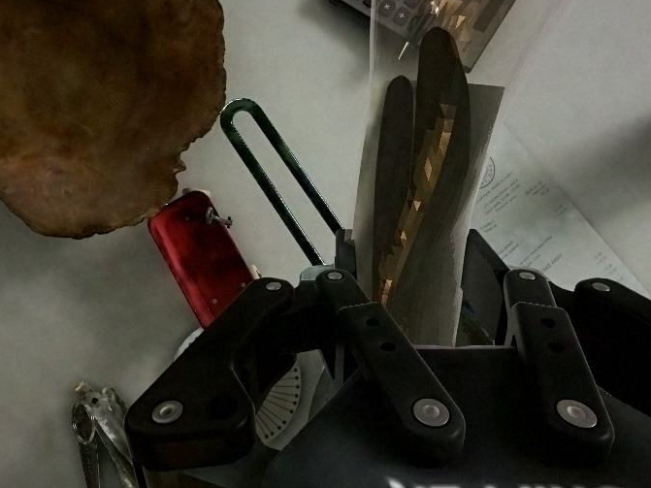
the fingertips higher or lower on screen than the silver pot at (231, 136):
lower
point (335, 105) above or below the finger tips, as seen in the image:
above
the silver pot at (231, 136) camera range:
8.9 in
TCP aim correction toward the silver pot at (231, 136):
3.3 in to the left and 1.3 in up
